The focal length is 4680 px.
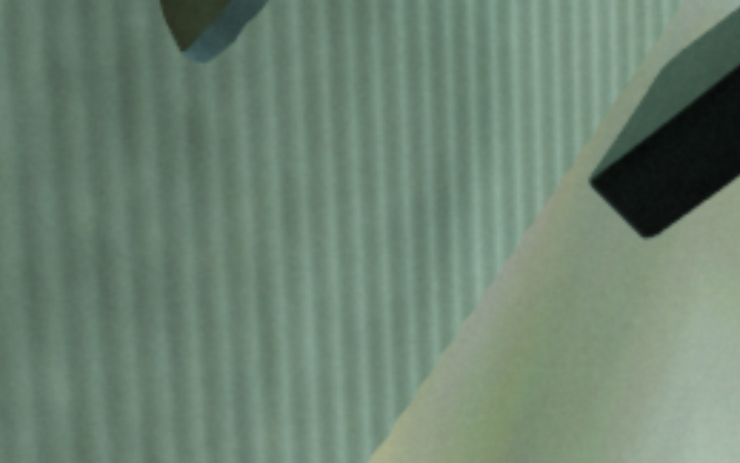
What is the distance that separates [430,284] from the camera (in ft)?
1.25

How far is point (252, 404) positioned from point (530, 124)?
69 mm

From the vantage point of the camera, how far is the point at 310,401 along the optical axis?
353mm

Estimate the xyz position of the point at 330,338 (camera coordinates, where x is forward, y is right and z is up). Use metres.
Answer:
(0.357, -0.003, -0.008)

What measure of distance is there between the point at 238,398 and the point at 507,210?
0.07m

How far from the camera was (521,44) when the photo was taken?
0.40 meters

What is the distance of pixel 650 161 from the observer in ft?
1.22

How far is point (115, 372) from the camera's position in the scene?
1.030 feet

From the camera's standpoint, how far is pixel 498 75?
0.39m

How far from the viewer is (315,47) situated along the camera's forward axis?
34.6cm

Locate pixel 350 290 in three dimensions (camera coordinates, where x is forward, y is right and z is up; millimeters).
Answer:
(360, -2, -5)

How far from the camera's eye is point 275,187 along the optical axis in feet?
1.12

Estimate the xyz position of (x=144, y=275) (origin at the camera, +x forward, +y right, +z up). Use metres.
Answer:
(0.317, -0.015, -0.003)

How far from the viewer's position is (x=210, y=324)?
331 millimetres
